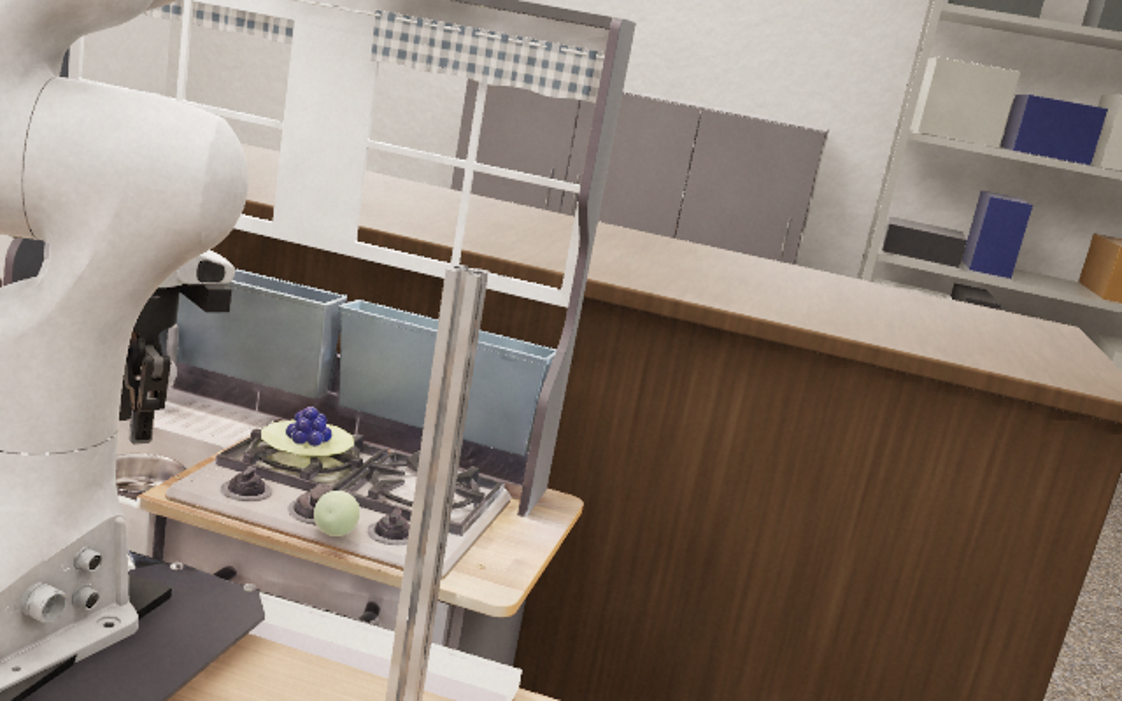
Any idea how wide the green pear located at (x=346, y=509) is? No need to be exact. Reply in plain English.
Edge to edge, the green pear located at (x=346, y=509) spans 4 centimeters.
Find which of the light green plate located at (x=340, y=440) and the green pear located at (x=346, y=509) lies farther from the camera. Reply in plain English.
In terms of distance to the camera, between the light green plate located at (x=340, y=440) and the green pear located at (x=346, y=509) the larger belongs to the light green plate.
